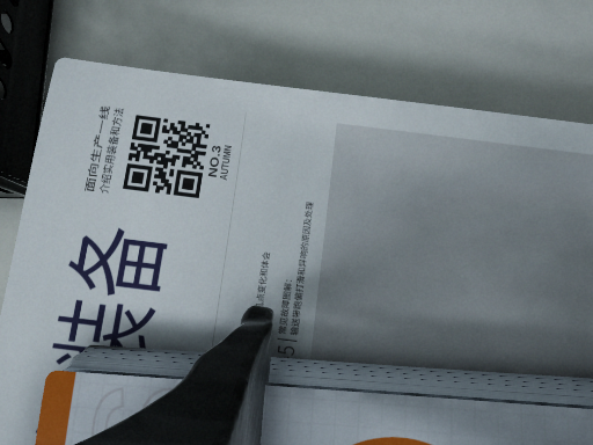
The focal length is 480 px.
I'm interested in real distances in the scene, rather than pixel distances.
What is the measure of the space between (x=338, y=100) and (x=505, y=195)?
2.15 inches

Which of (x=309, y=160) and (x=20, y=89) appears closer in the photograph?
(x=309, y=160)

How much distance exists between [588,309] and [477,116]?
62mm

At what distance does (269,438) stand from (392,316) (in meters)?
0.04

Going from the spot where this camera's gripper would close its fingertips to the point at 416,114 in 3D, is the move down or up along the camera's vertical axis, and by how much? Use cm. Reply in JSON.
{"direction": "up", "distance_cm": 6.3}

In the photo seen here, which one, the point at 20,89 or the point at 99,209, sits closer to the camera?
the point at 99,209

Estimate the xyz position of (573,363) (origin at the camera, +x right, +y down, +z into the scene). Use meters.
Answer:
(0.075, 0.038, 0.128)

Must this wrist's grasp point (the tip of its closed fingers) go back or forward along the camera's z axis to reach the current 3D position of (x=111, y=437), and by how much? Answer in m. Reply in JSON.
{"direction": "back", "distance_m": 0.059}

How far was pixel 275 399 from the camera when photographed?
10.8cm

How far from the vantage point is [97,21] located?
207mm

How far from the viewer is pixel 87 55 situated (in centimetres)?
20.5

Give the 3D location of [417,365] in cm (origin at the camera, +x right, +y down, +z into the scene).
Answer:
(3.2, 3.8, 12.7)

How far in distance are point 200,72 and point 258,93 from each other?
0.08m

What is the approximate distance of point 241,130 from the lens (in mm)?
136

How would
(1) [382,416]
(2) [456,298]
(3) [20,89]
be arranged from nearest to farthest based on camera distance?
1. (1) [382,416]
2. (2) [456,298]
3. (3) [20,89]

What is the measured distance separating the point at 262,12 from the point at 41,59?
96 mm

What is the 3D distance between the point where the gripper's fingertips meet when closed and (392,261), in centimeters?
3.1

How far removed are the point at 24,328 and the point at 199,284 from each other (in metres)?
0.05

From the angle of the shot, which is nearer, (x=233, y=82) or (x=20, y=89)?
(x=233, y=82)

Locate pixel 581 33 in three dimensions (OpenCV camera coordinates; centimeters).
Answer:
(12.5, -8.3, 20.9)

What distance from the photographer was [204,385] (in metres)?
0.08

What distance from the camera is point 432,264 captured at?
13.2 centimetres

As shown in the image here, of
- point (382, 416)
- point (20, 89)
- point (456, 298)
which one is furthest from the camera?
point (20, 89)

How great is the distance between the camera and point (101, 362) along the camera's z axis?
11.8cm

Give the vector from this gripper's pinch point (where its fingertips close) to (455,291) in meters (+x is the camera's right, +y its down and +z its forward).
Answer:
(-0.002, -0.013, 0.012)

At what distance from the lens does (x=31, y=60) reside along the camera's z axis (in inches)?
7.58

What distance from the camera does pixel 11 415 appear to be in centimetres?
12.3
